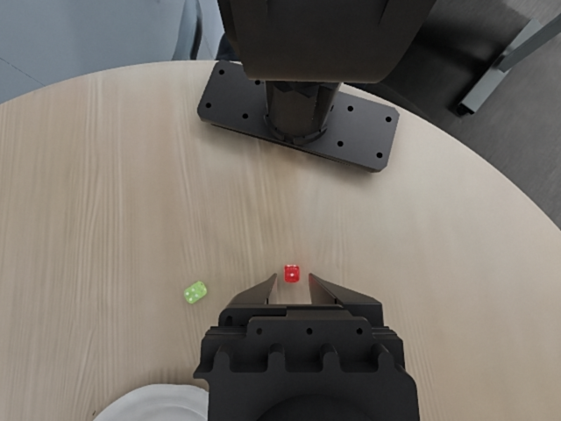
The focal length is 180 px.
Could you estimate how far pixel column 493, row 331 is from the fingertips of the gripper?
My estimate: 20.0 centimeters.

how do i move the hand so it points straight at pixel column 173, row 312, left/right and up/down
Roughly 11.6 centimeters to the left and 3.3 centimeters down.

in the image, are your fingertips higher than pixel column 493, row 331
Yes.

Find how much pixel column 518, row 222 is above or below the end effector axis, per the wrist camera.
About 5.5 centimeters up.

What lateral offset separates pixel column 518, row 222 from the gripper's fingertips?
Just about 23.5 centimeters to the right.

